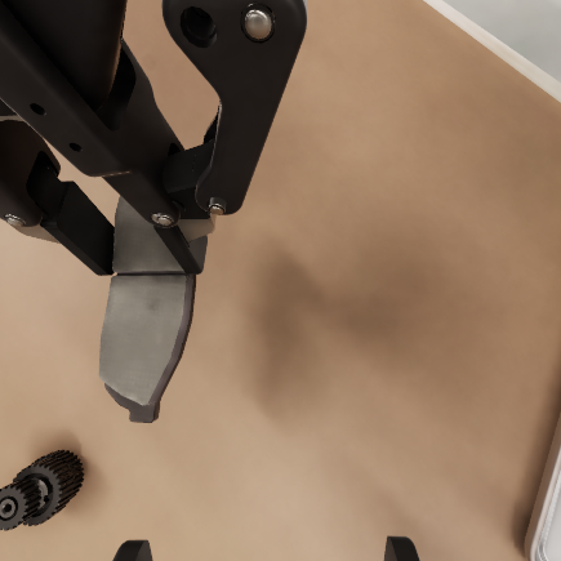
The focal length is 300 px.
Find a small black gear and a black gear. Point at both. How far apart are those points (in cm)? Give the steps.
Small black gear: pixel (21, 493), depth ≈ 16.4 cm
Black gear: pixel (53, 494), depth ≈ 17.2 cm
Offset across the image ≈ 1.3 cm
Depth offset = 17.2 - 16.4 = 0.8 cm
Total distance = sqrt(offset across the image^2 + depth offset^2) = sqrt(1.3^2 + 0.8^2) = 1.5 cm
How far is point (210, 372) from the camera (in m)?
0.203
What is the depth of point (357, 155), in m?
0.228
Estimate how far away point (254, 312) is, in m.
0.209
